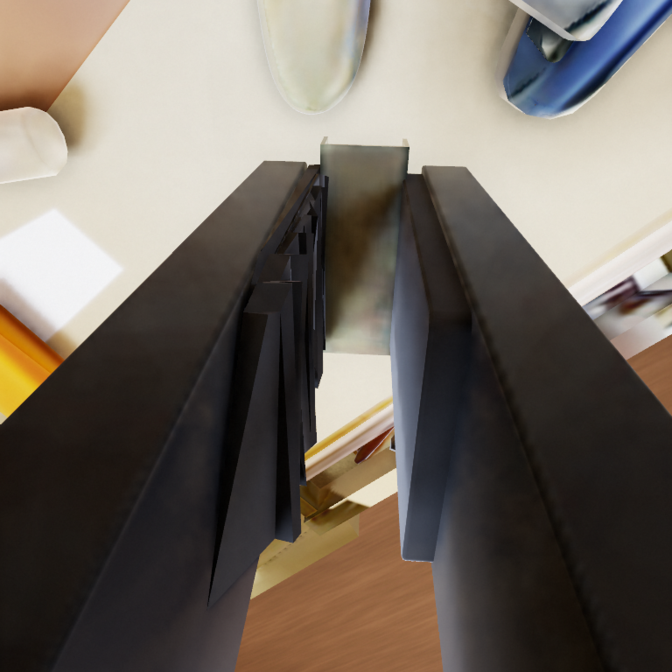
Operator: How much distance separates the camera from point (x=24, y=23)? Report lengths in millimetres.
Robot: 107 mm
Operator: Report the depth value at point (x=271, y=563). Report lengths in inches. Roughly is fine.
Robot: 32 in
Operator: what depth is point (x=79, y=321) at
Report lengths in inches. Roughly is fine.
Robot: 6 in
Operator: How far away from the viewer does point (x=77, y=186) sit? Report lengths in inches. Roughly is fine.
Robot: 5 in
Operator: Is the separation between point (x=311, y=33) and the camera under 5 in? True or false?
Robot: true
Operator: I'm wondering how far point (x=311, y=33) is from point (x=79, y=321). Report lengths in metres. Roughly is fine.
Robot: 0.09 m
